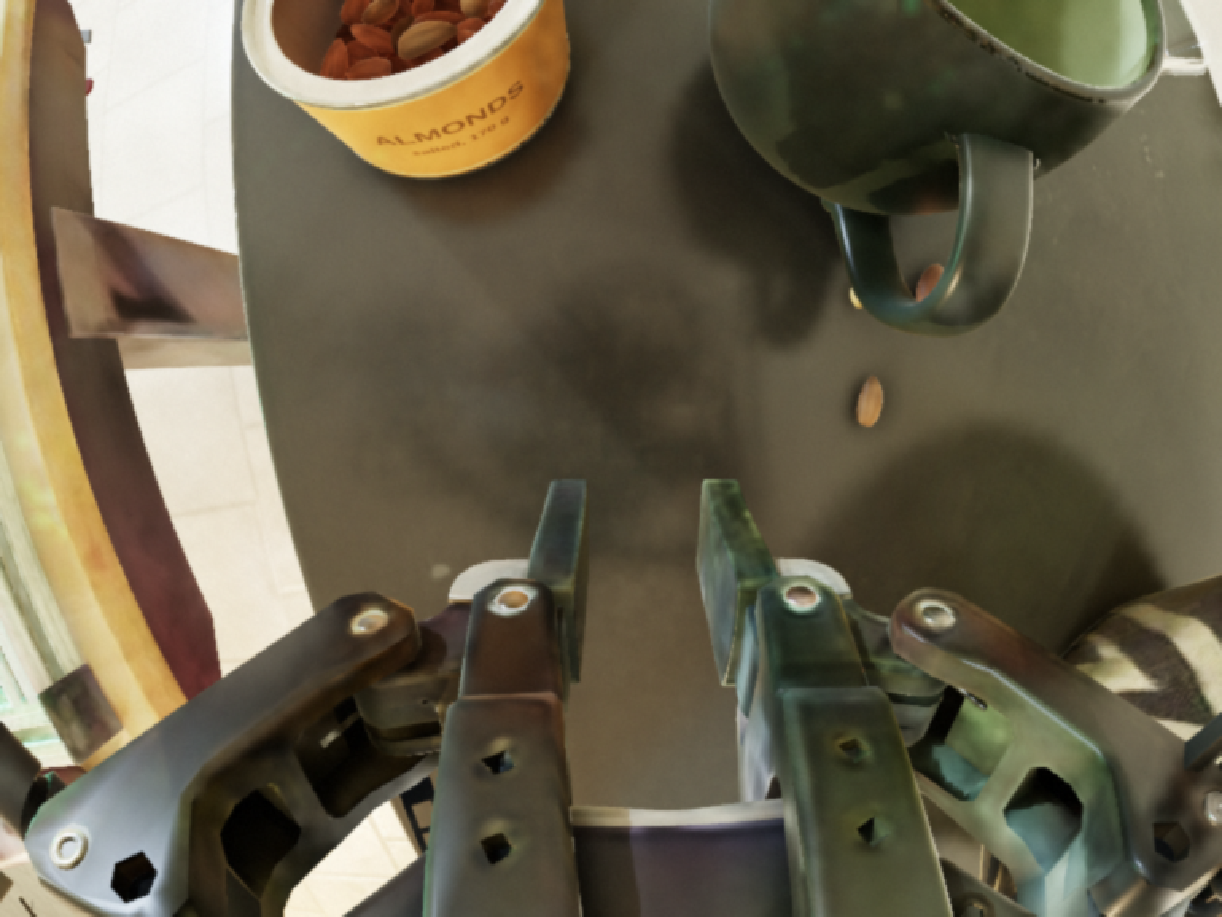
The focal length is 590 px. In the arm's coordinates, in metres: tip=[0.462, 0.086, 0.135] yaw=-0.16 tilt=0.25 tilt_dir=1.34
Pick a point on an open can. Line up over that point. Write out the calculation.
Open can: pixel (476, 105)
Spot straight below the gripper: (627, 468)
Error right in the picture: about -0.040 m
Error up in the picture: about 0.100 m
Picture right, in the arm's axes = (cos(yaw), sin(yaw)) = (cos(-0.16), sin(-0.16)) = (0.987, -0.159)
Picture up, in the arm's axes = (-sin(yaw), cos(yaw)) = (0.159, 0.987)
Move = error right * picture right + error up * picture up = -0.040 * (0.987, -0.159) + 0.100 * (0.159, 0.987) = (-0.024, 0.105) m
Target = tip + move = (0.462, 0.086) + (-0.024, 0.105) = (0.438, 0.191) m
Distance to move = sqrt((-0.024)^2 + 0.105^2) = 0.108 m
Lined up before moving (within 0.02 m)? 0.108 >= 0.02, so no
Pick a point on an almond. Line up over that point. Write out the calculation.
Almond: pixel (414, 39)
Spot straight below the gripper: (627, 468)
Error right in the picture: about -0.063 m
Error up in the picture: about 0.131 m
Picture right, in the arm's axes = (cos(yaw), sin(yaw)) = (cos(-0.16), sin(-0.16)) = (0.987, -0.159)
Picture up, in the arm's axes = (-sin(yaw), cos(yaw)) = (0.159, 0.987)
Move = error right * picture right + error up * picture up = -0.063 * (0.987, -0.159) + 0.131 * (0.159, 0.987) = (-0.041, 0.139) m
Target = tip + move = (0.462, 0.086) + (-0.041, 0.139) = (0.421, 0.225) m
Distance to move = sqrt((-0.041)^2 + 0.139^2) = 0.145 m
Lined up before moving (within 0.02 m)? 0.145 >= 0.02, so no
